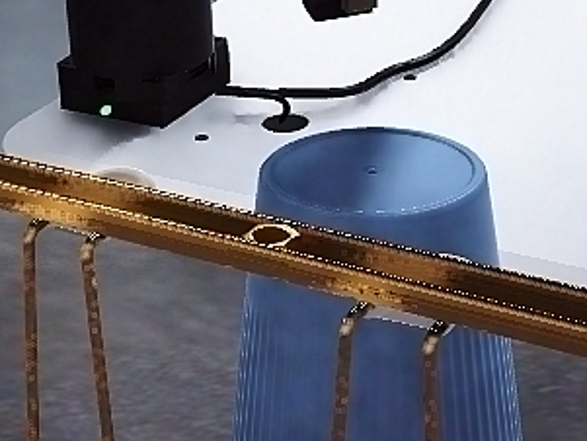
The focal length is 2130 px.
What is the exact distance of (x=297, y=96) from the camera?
2.882 feet

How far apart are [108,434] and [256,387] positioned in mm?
65

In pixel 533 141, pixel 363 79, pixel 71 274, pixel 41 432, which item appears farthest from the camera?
pixel 363 79

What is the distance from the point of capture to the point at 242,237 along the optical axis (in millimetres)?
382

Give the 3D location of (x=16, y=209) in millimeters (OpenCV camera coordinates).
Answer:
(-53, -2, 406)

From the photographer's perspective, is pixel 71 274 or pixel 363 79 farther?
pixel 363 79

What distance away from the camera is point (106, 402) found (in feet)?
1.56

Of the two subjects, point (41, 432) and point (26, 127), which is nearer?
point (41, 432)

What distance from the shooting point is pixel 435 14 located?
0.98 metres

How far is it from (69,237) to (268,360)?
280mm

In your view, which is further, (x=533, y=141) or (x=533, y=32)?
(x=533, y=32)

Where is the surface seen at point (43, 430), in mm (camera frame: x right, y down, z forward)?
(-78, 66, 668)

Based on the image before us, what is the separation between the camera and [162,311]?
73.8 cm

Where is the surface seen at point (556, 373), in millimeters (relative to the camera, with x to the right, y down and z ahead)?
(85, 49, 690)

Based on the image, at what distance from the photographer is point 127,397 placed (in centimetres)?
68.5

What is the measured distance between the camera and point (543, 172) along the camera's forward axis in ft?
2.70

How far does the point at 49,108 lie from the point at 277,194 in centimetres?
39.9

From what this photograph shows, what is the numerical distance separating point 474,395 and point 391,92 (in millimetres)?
387

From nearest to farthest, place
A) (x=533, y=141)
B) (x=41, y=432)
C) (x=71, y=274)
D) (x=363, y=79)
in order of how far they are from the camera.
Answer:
(x=41, y=432), (x=71, y=274), (x=533, y=141), (x=363, y=79)

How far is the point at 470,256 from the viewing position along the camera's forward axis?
0.52m

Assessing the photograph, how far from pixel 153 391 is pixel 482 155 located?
0.21 m

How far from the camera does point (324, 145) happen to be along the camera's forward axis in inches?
21.38

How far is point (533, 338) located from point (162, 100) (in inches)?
20.90
